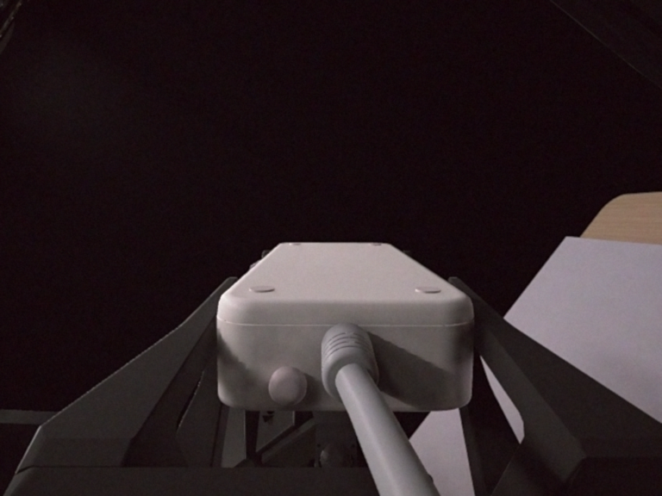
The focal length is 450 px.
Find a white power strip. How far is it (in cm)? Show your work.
Pixel: (368, 291)
Endpoints: (217, 327), (473, 327)
Span in the image = 473 - 217 = 256 px
Actual span ≈ 6.5 cm
Depth = focal length * actual span / span in the image = 450 * 6.5 / 256 = 11.4 cm
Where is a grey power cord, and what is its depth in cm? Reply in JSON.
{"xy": [393, 452], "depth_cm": 6.1}
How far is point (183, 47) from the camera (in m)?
1.373
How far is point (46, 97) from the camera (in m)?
1.378
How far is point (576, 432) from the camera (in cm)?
7.9
